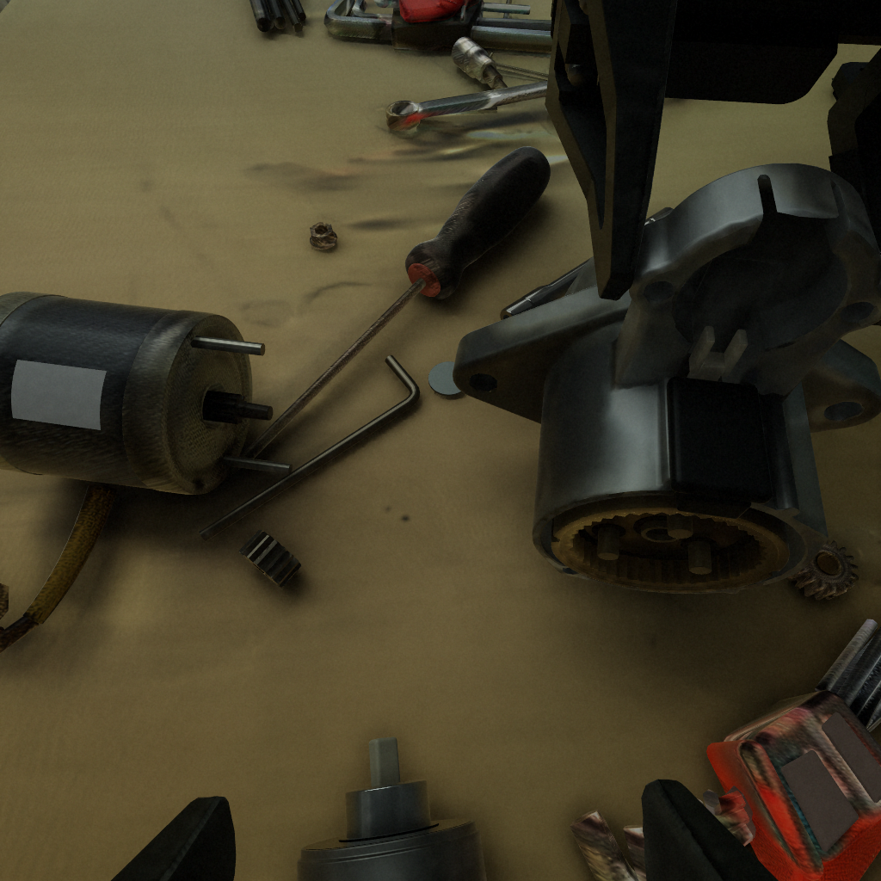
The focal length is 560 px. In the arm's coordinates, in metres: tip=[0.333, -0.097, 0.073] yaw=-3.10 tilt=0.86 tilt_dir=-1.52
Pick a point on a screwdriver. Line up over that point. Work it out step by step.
Screwdriver: pixel (473, 232)
Going straight down, the gripper lands at: (445, 792)
Error right in the picture ≈ 0.020 m
Error up in the picture ≈ 0.237 m
Picture right, in the arm's axes = (cos(yaw), sin(yaw)) = (cos(-3.10), sin(-3.10)) = (-0.999, -0.042)
Picture up, in the arm's axes = (-sin(yaw), cos(yaw)) = (0.042, -0.999)
Move = error right · picture right + error up · picture up = 0.020 · (-0.999, -0.042) + 0.237 · (0.042, -0.999) = (-0.010, -0.238) m
Goal = tip + move = (0.333, -0.097) + (-0.010, -0.238) = (0.323, -0.335) m
Length of the move = √((-0.010)² + (-0.238)²) = 0.238 m
Lined up already (within 0.02 m)? 0.238 ≥ 0.02, so no
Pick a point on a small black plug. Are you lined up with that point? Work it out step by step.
Small black plug: pixel (725, 419)
Going straight down, the gripper lands at: (445, 792)
Error right in the picture ≈ 0.068 m
Error up in the picture ≈ 0.075 m
Picture right, in the arm's axes = (cos(yaw), sin(yaw)) = (cos(-3.10), sin(-3.10)) = (-0.999, -0.042)
Picture up, in the arm's axes = (-sin(yaw), cos(yaw)) = (0.042, -0.999)
Move = error right · picture right + error up · picture up = 0.068 · (-0.999, -0.042) + 0.075 · (0.042, -0.999) = (-0.065, -0.078) m
Goal = tip + move = (0.333, -0.097) + (-0.065, -0.078) = (0.268, -0.175) m
Length of the move = √((-0.065)² + (-0.078)²) = 0.102 m
Lined up (within 0.02 m)? 0.102 ≥ 0.02, so no
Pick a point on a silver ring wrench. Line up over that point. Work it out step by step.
Silver ring wrench: pixel (399, 118)
Going straight down, the gripper lands at: (445, 792)
Error right in the picture ≈ -0.020 m
Error up in the picture ≈ 0.360 m
Picture right, in the arm's axes = (cos(yaw), sin(yaw)) = (cos(-3.10), sin(-3.10)) = (-0.999, -0.042)
Picture up, in the arm's axes = (-sin(yaw), cos(yaw)) = (0.042, -0.999)
Move = error right · picture right + error up · picture up = -0.020 · (-0.999, -0.042) + 0.360 · (0.042, -0.999) = (0.035, -0.359) m
Goal = tip + move = (0.333, -0.097) + (0.035, -0.359) = (0.368, -0.456) m
Length of the move = √(0.035² + (-0.359)²) = 0.361 m
Lined up already (within 0.02 m)? 0.361 ≥ 0.02, so no
